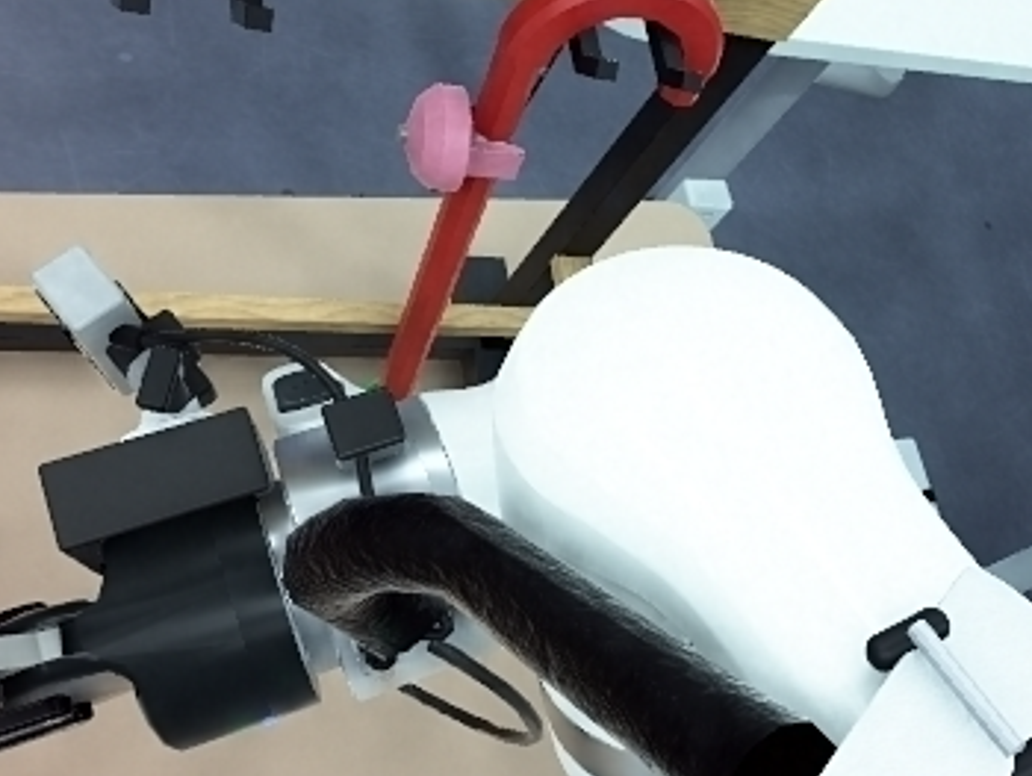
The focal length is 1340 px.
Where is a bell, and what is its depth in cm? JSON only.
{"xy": [455, 151], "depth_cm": 49.7}
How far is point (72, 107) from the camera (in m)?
1.734
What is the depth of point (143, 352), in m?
0.421
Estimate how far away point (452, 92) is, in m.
0.501
